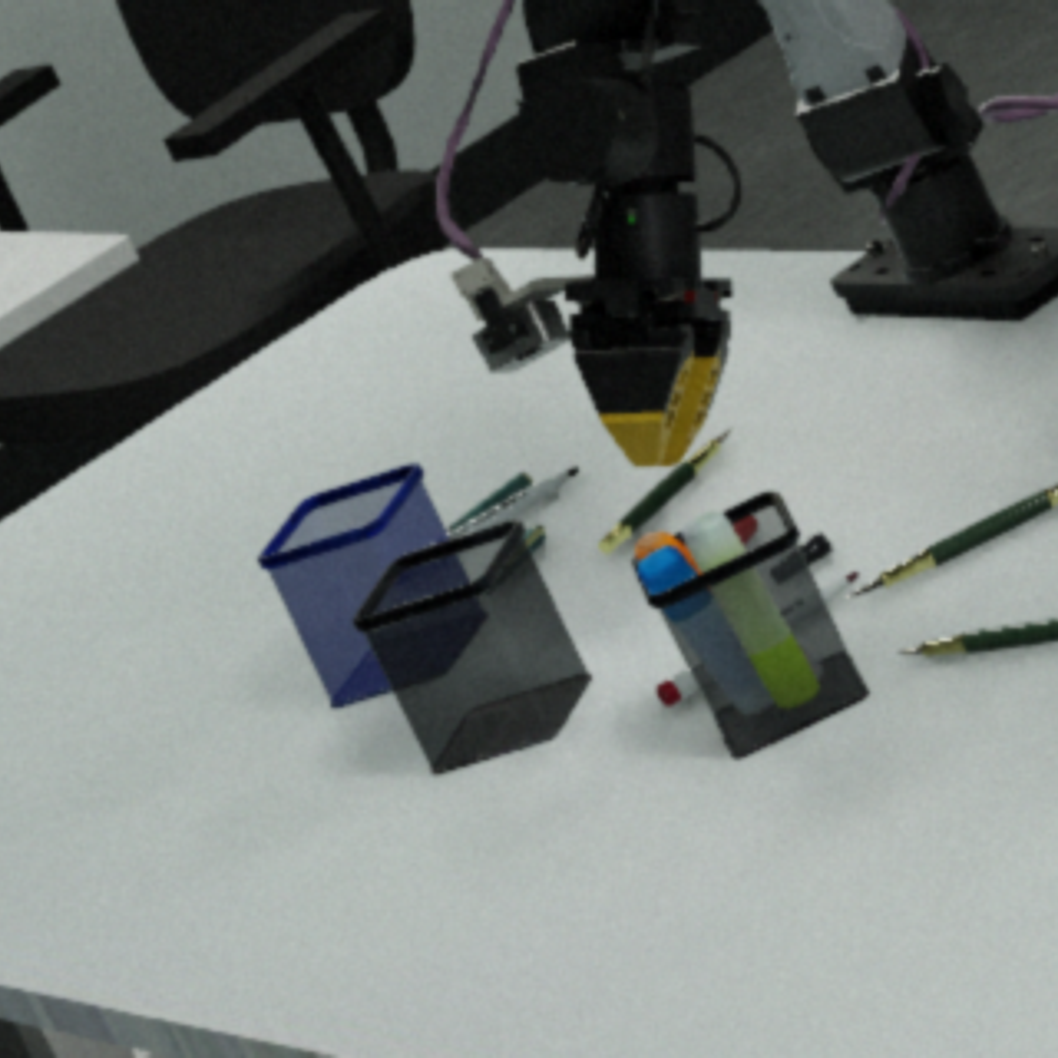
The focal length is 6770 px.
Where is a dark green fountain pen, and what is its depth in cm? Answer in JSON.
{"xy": [666, 494], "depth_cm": 388.2}
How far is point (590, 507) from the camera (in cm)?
394.5
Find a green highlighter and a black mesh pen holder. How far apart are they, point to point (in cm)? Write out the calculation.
Green highlighter: pixel (719, 547), depth ≈ 342.3 cm
Black mesh pen holder: pixel (725, 613), depth ≈ 343.5 cm
Gap in the image plane ≈ 3.4 cm
Depth gap = 343.5 − 342.3 = 1.2 cm
Straight-line distance = √(gap in the image plane² + depth gap²) = √(3.4² + 1.2²) = 3.6 cm
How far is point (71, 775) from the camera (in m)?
3.922
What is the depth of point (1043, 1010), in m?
3.003
